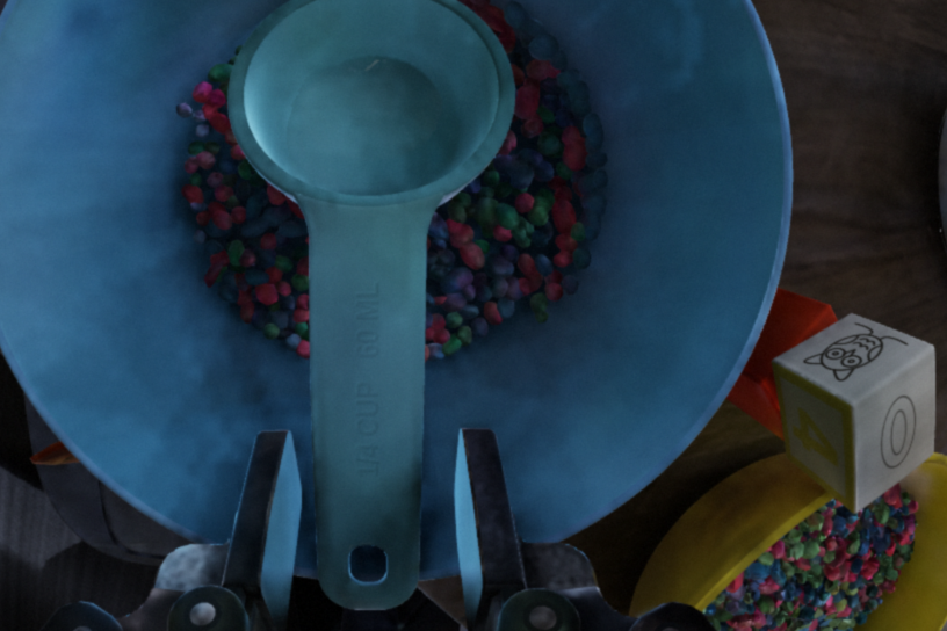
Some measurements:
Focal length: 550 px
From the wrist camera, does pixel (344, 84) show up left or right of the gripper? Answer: Hmm, left.
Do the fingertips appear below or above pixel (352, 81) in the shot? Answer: The fingertips appear below pixel (352, 81) in the shot.
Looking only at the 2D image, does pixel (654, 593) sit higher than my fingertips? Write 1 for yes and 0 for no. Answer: 0.
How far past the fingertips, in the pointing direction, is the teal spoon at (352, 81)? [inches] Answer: About 2.9 in along the axis.
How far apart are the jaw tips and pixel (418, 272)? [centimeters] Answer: 3.9 cm.
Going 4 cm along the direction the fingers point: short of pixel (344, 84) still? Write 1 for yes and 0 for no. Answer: 1
